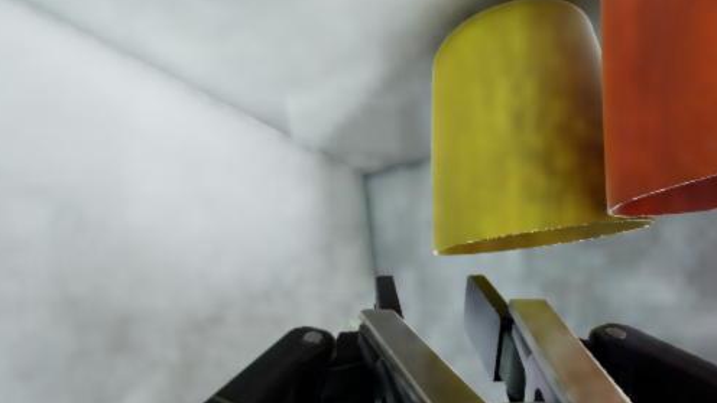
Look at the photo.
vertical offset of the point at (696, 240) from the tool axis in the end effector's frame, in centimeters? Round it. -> Down by 1 centimeter.
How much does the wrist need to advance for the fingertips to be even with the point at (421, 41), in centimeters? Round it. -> 4 centimeters.
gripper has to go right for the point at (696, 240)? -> Yes.
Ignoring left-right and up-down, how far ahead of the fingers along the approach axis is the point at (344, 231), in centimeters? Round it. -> 15 centimeters.
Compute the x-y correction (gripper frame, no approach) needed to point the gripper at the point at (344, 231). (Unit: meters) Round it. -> Left by 0.03 meters, down by 0.02 meters.
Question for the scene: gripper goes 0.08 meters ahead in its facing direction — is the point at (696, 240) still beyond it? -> Yes.
